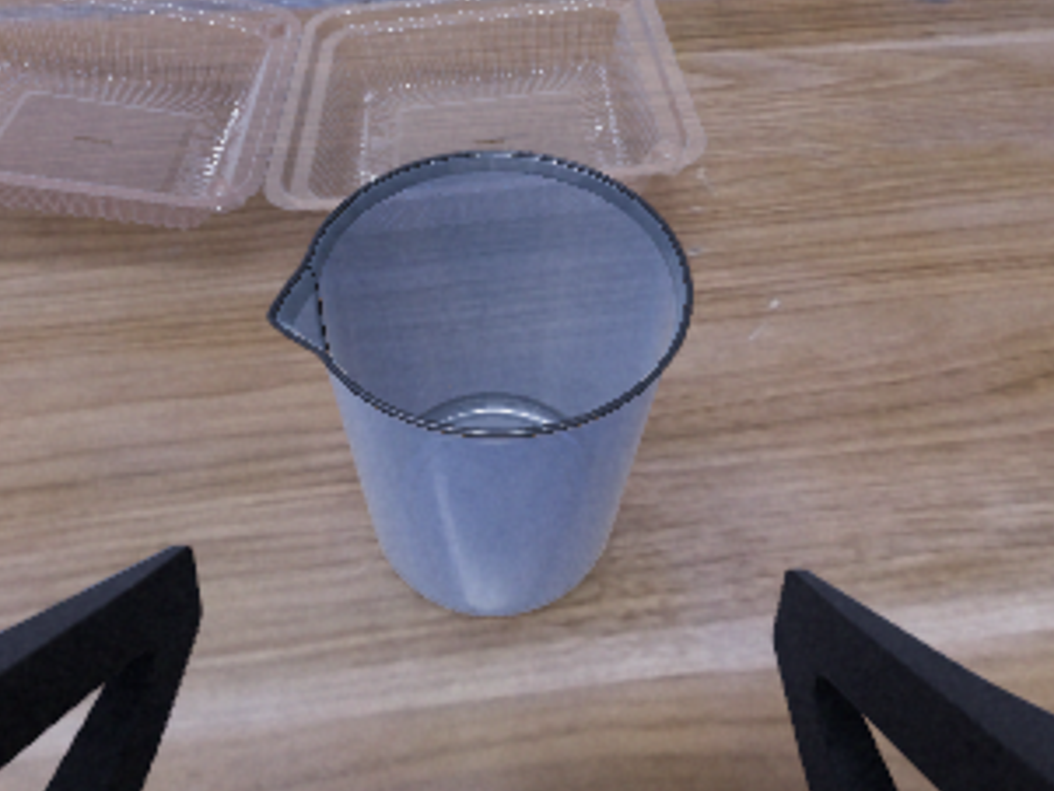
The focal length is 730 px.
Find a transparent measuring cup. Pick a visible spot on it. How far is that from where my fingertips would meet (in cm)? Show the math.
Where the fingertips would meet: pixel (487, 593), depth ≈ 11.2 cm
Transparent measuring cup: pixel (467, 421), depth ≈ 22.5 cm
Ahead = object depth - fingertip depth = 22.5 - 11.2 = 11.3 cm
Right of the fingertips ≈ -0.9 cm
Down from the fingertips ≈ -1.0 cm
Total distance = √(ahead² + right² + down²) = √(11.3² + (-0.9)² + (-1.0)²) = 11.4 cm
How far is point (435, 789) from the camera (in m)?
0.16
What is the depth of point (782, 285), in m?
0.27
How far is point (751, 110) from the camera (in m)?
0.34
